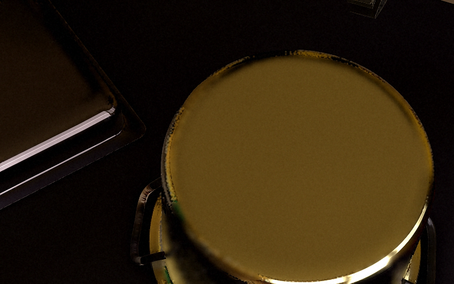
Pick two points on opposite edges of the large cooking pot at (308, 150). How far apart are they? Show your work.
Physical size ≈ 24.6 cm
Edges: (160, 166), (434, 166)
Size in pixels = 434 - 160 = 274 px
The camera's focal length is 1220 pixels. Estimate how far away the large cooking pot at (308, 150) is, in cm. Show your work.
Depth = focal length * physical size / size in pixels = 1220 * 24.6 / 274 = 109.5 cm
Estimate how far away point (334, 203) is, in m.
1.07
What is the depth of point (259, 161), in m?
1.09
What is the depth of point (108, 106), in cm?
127.9
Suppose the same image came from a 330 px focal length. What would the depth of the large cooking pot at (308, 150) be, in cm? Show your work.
Depth = focal length * physical size / size in pixels = 330 * 24.6 / 274 = 29.6 cm
